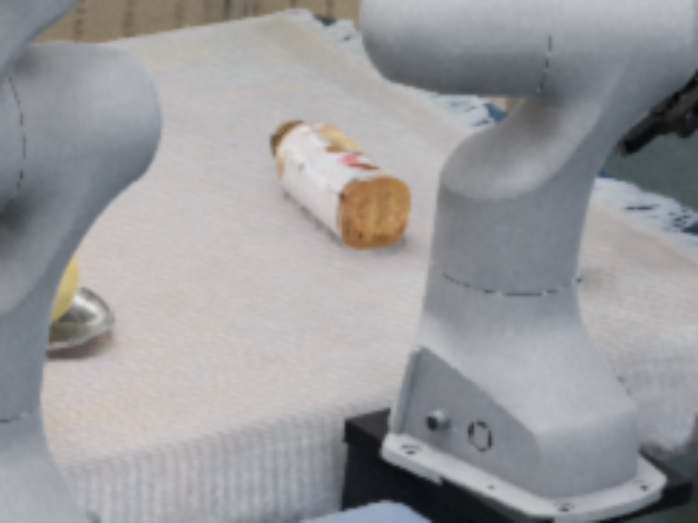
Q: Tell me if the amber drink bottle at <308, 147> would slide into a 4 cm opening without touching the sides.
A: nope
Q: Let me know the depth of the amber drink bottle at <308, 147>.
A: 464 cm
